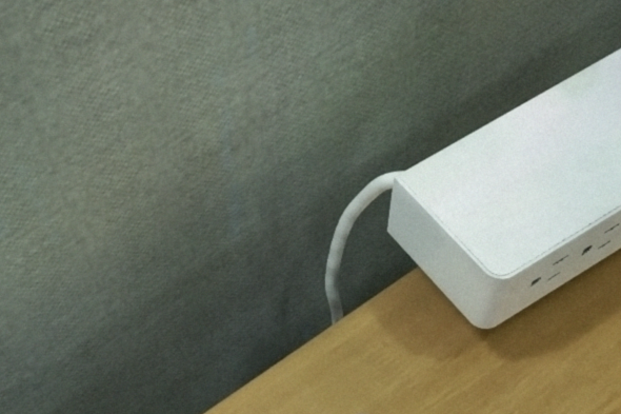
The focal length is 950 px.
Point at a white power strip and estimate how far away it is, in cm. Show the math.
Position in the image: (475, 230)
Endpoints: (516, 107), (608, 254)
Apparent size = √((608 - 516)² + (254 - 107)²) = 173 px
Physical size ≈ 7.9 cm
Depth = focal length · physical size / apparent size = 950 · 7.9 / 173 = 43.4 cm
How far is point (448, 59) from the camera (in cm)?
54.9
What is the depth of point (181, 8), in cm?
40.3
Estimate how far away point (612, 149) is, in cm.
42.0
